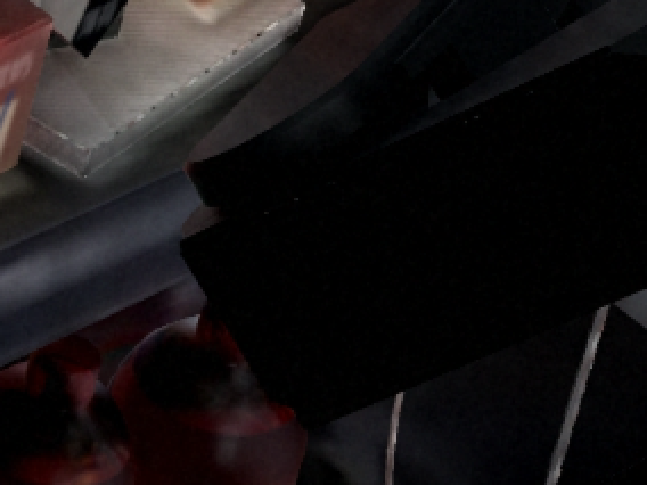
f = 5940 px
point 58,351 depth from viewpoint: 2.65 m
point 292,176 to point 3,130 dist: 0.43 m
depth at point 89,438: 2.65 m
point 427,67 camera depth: 2.05 m
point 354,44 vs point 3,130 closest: Point 354,44
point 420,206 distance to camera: 1.98 m
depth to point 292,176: 2.02 m
